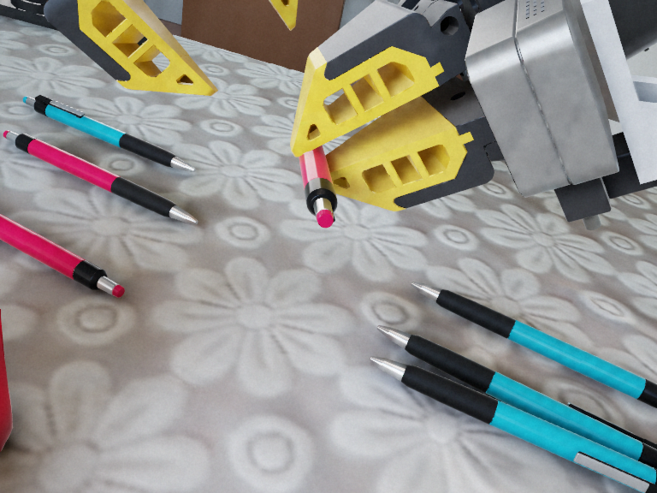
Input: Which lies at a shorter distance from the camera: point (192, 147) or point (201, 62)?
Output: point (192, 147)
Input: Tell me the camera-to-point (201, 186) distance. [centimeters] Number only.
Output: 35.0
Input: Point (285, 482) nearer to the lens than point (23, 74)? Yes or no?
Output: Yes
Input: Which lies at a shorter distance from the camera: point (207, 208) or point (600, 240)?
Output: point (207, 208)
